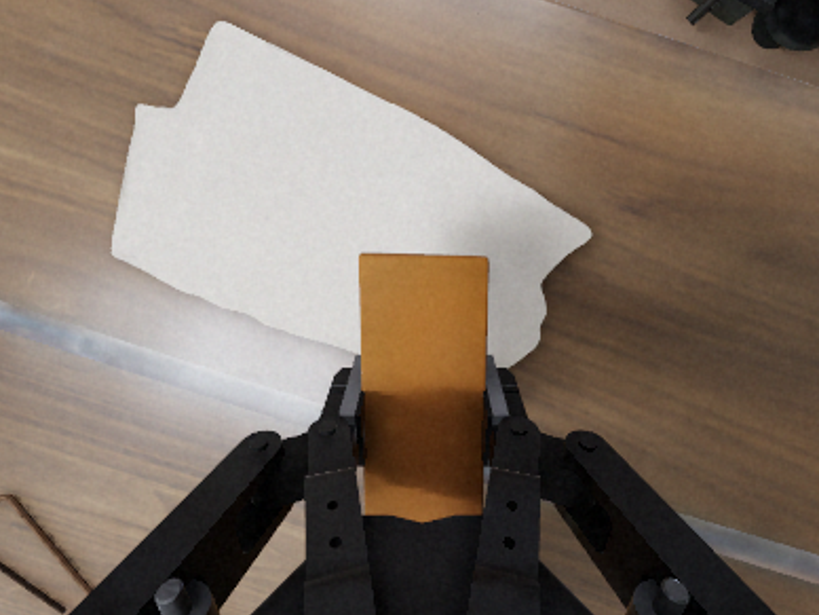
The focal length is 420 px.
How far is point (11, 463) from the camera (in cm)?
27.1
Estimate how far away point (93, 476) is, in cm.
26.9
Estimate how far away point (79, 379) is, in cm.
26.2
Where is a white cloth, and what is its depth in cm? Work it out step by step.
Position in the image: (245, 155)
Edges: (285, 329), (396, 105)
Apparent size = sqrt((396 - 285)^2 + (329 - 105)^2) = 250 px
True size: about 14.3 cm
Depth = focal length * true size / apparent size = 420 * 14.3 / 250 = 24.0 cm
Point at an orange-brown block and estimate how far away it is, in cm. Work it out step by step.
Position in the image: (442, 360)
Edges: (361, 386), (484, 386)
Apparent size = 484 - 361 = 123 px
True size: about 4.1 cm
Depth = focal length * true size / apparent size = 420 * 4.1 / 123 = 14.0 cm
